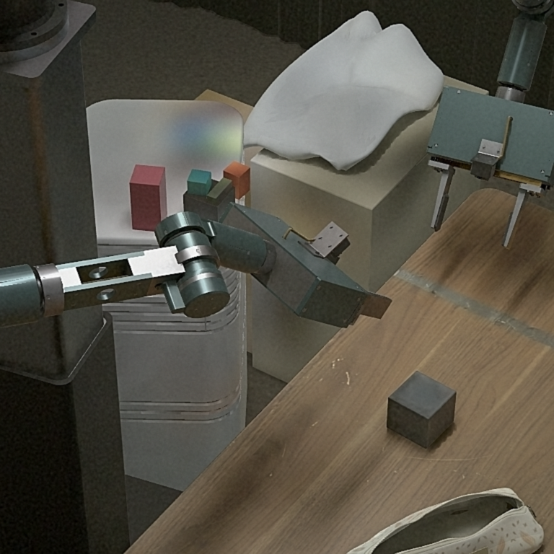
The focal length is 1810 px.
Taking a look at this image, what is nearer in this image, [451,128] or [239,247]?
[239,247]

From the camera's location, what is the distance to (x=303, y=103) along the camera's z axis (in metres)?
3.068

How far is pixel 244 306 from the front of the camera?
309.1cm

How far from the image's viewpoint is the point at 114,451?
2378mm

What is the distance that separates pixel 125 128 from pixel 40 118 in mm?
985

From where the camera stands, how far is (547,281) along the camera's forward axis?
87.44 inches

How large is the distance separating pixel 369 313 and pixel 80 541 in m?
0.655

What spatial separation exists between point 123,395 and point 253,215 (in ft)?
3.661

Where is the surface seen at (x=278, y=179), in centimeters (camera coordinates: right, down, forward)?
(0.2, -16.2, 303.0)

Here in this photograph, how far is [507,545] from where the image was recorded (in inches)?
73.74

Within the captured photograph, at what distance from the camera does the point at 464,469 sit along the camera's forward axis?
198.4cm

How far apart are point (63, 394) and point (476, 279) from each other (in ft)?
1.716

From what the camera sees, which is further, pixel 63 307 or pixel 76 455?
pixel 76 455

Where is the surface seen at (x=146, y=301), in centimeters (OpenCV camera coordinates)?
(-20.0, 3.8, 278.6)

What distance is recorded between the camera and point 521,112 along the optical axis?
6.949 feet

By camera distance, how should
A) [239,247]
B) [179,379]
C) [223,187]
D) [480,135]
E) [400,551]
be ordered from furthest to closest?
1. [179,379]
2. [223,187]
3. [480,135]
4. [400,551]
5. [239,247]

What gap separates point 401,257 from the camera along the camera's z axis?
3130 millimetres

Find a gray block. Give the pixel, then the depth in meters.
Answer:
(412, 414), 1.989 meters
